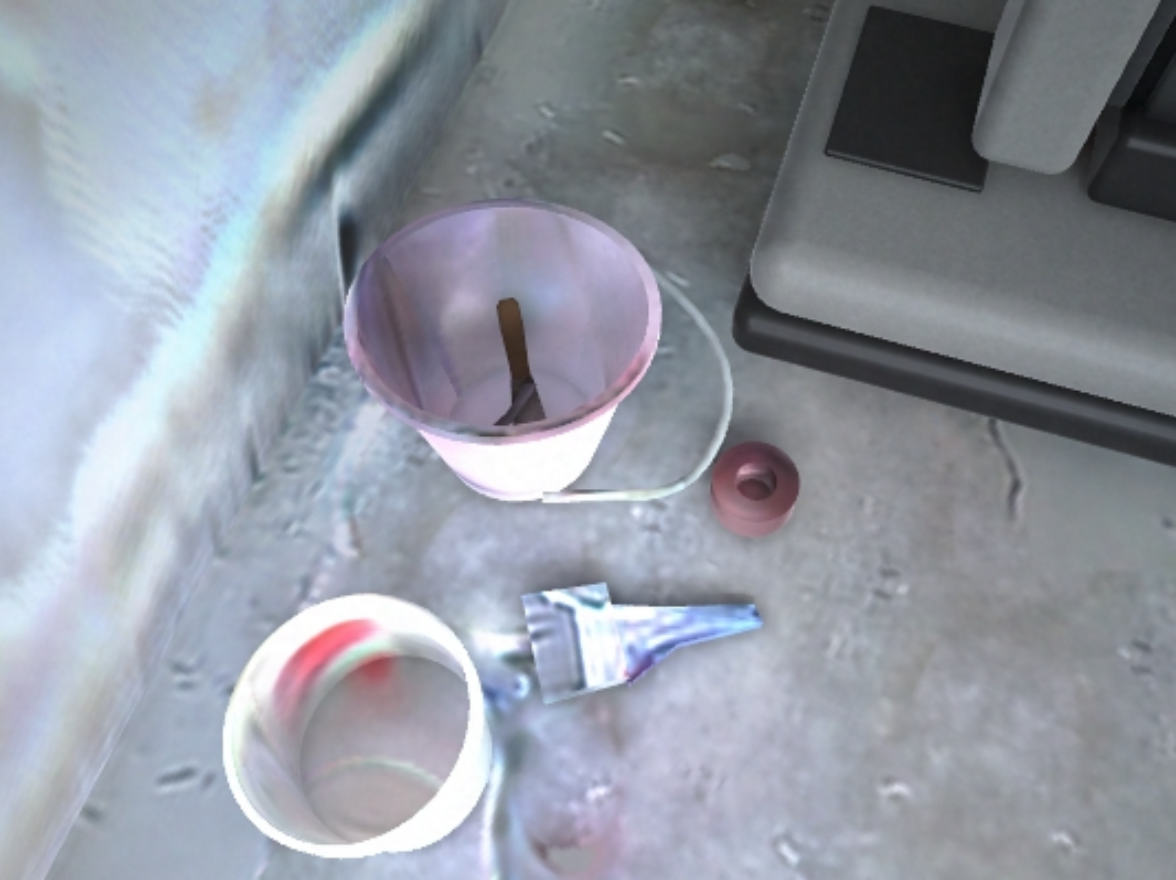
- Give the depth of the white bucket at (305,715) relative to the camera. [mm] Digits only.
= 882
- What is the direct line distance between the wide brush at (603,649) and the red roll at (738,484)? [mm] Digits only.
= 216
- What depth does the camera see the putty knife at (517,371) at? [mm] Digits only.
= 1024
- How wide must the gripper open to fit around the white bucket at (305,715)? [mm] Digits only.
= 186
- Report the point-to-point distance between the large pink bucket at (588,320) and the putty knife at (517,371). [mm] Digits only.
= 85
